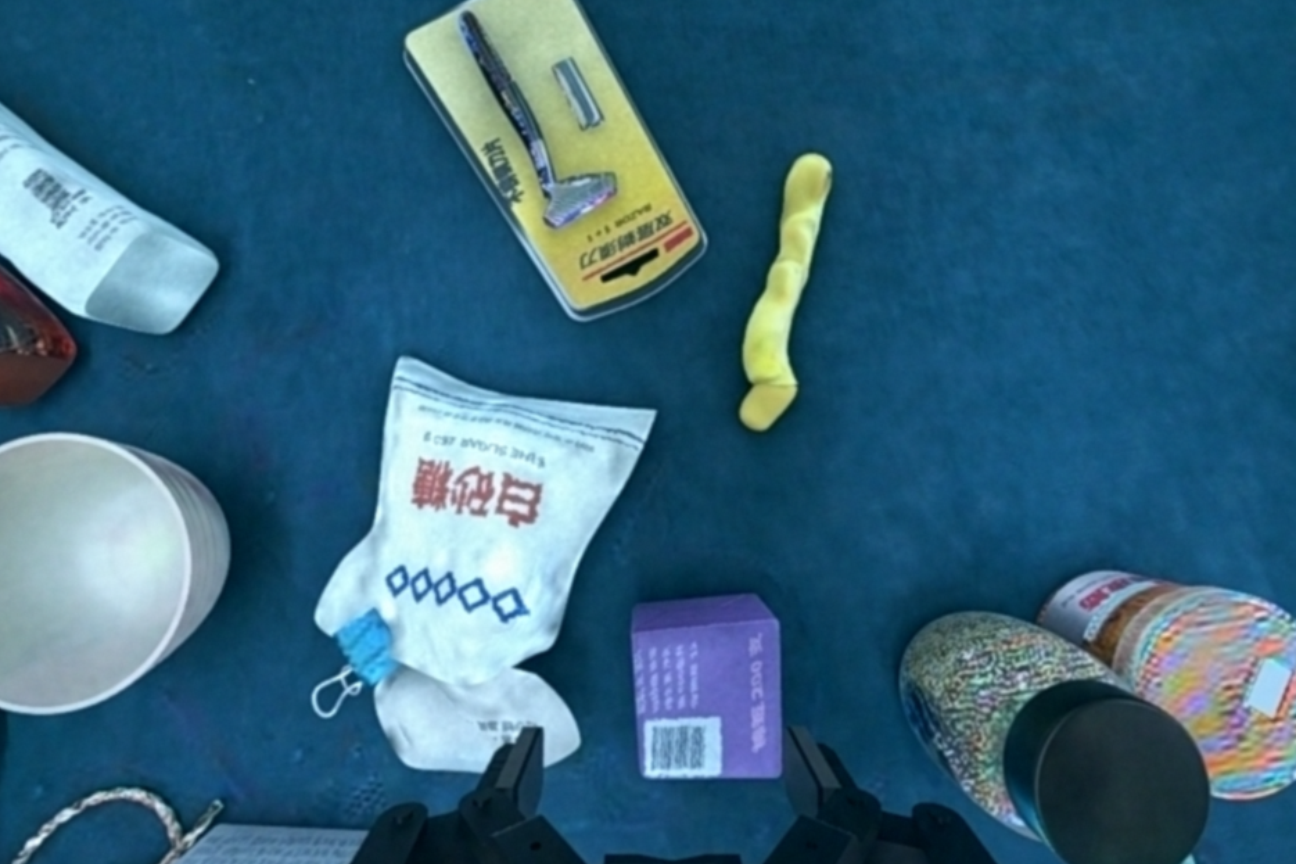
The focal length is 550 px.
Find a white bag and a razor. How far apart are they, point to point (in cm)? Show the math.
White bag: pixel (535, 486), depth ~ 25.2 cm
Razor: pixel (509, 85), depth ~ 28.7 cm
Offset across the image ~ 20.6 cm
Depth offset = 28.7 - 25.2 = 3.5 cm
Straight-line distance = sqrt(offset across the image**2 + depth offset**2) = sqrt(20.6**2 + 3.5**2) = 20.9 cm
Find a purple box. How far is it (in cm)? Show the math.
Position in the image: (725, 667)
Edges: (635, 688), (780, 685)
Size in the image = sqrt((780 - 635)**2 + (688 - 685)**2) = 145 px
Real size ~ 6.6 cm
Depth = focal length * real size / size in the image = 550 * 6.6 / 145 = 25.0 cm
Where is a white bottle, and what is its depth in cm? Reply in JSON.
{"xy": [56, 244], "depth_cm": 24.6}
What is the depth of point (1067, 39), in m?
0.319
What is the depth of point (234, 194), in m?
0.307
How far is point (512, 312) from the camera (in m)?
0.306
